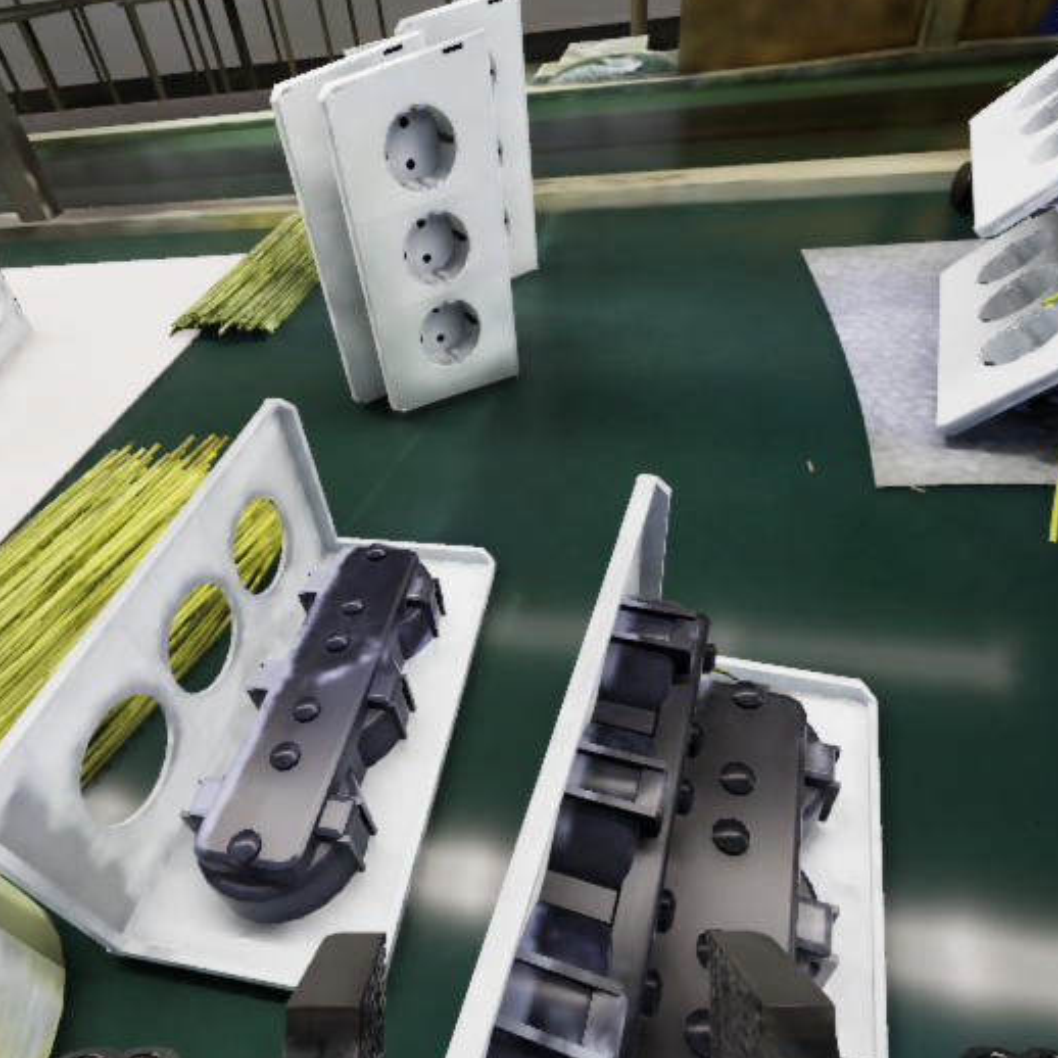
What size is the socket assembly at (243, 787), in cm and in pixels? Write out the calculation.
Real span ≈ 18.9 cm
Opposite edges: (116, 955), (430, 543)
Span in the image = √((430 - 116)² + (955 - 543)²) = 518 px
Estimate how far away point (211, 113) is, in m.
1.256
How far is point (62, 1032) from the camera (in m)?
0.204
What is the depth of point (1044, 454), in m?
0.333
